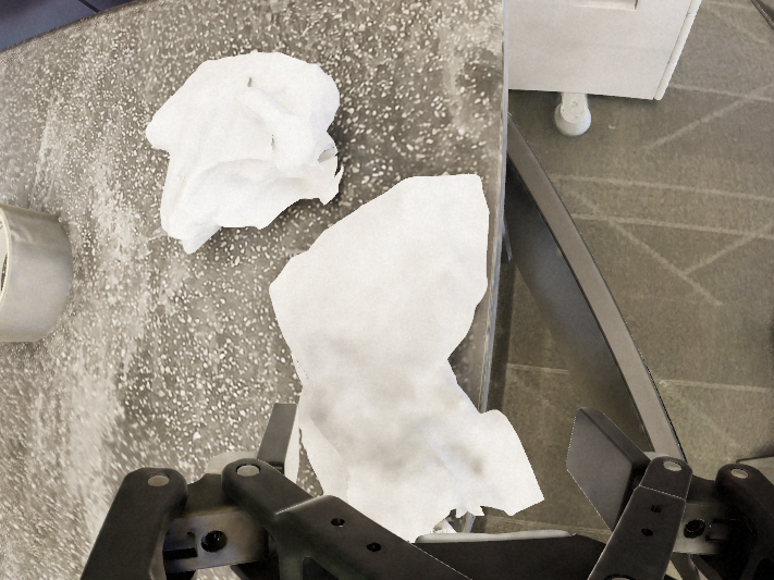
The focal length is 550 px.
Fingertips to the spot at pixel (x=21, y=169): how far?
About 332 mm straight-line.
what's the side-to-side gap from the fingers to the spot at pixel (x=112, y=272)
About 160 mm left, I think.
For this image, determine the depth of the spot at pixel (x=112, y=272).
The spot at pixel (x=112, y=272) sits about 291 mm away.
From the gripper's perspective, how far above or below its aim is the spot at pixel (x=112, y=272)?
The spot at pixel (x=112, y=272) is 25 mm up.
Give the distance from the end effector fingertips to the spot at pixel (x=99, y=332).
About 210 mm.
